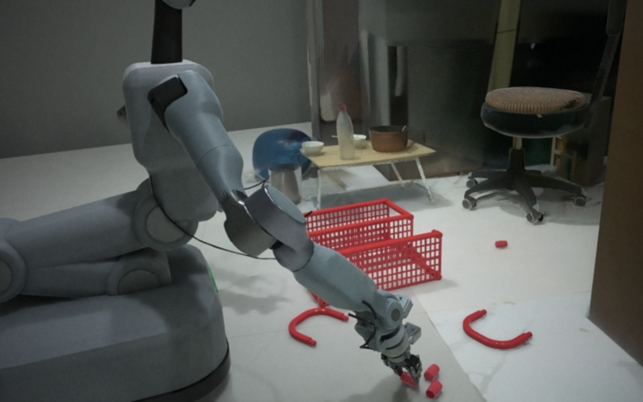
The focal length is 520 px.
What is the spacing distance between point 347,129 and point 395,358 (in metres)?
1.313

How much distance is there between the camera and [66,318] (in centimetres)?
119.2

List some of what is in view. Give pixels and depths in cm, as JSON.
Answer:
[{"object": "brown cooking pot", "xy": [384, 141], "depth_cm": 243.3}, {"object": "low folding table", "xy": [324, 159], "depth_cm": 240.8}, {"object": "translucent bottle", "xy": [345, 119], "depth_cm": 229.7}, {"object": "red plastic rack", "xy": [392, 244], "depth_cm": 170.3}, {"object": "red curved handle", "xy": [310, 311], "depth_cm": 162.4}, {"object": "office chair", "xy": [521, 114], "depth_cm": 214.4}]

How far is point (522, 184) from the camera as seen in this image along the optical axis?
2363mm

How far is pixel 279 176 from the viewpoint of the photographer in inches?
101.44

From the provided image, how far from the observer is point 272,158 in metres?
2.968

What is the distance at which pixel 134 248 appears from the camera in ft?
4.221

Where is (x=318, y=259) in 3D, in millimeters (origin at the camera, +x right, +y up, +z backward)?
(-5, -107, -965)

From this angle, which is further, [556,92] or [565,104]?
[556,92]

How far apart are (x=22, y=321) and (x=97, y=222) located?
273 millimetres

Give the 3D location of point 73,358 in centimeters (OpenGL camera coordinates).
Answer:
(-52.2, -33.2, -110.1)

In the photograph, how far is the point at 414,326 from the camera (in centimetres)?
124.9

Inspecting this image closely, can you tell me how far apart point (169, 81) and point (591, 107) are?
1.822 m

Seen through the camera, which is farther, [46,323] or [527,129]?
[527,129]

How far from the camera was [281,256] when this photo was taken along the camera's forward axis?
94.4 centimetres

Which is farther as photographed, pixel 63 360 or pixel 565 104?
pixel 565 104

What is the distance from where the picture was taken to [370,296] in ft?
3.383

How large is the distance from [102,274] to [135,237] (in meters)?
0.120
